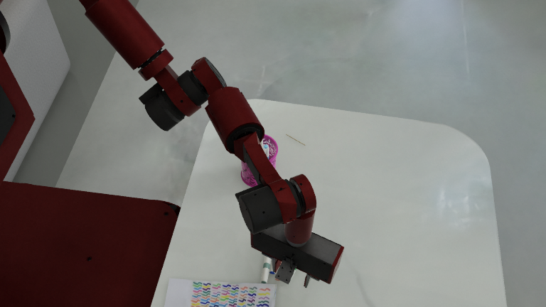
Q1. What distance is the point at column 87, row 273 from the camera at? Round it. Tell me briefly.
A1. Maybe 117 cm.

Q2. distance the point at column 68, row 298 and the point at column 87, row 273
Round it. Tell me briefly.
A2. About 6 cm apart.

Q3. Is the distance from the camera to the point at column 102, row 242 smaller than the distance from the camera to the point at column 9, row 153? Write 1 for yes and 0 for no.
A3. 0

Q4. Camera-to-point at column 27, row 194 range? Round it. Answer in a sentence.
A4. That's 129 cm.

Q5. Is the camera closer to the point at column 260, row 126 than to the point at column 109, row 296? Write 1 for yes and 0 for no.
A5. 1

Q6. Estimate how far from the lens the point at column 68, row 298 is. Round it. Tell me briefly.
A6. About 113 cm.

